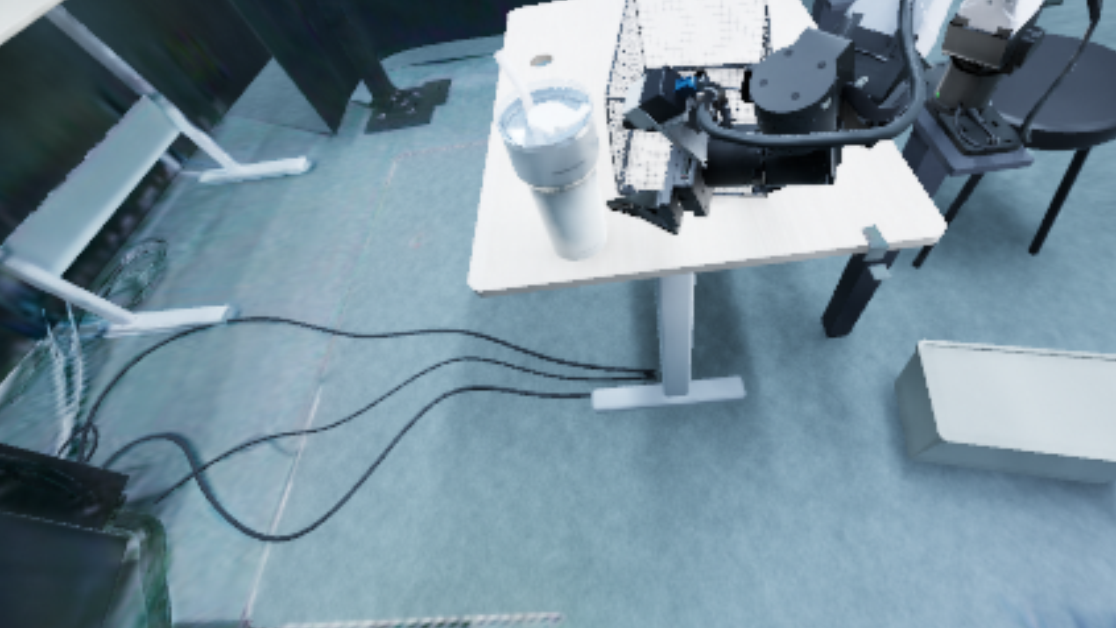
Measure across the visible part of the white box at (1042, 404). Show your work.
Actual span ≈ 23.5 cm
Endpoints: (1038, 474), (1047, 348)
Span in the image = sqrt((1047 - 1038)^2 + (474 - 348)^2) = 126 px
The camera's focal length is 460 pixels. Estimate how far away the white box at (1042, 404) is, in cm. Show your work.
Distance = focal length * actual span / span in the image = 460 * 23.5 / 126 = 85.8 cm
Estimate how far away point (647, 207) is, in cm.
42.8
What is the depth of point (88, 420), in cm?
131.4
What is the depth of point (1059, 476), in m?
0.88
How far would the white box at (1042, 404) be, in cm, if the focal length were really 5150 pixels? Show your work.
Distance = focal length * actual span / span in the image = 5150 * 23.5 / 126 = 960.5 cm
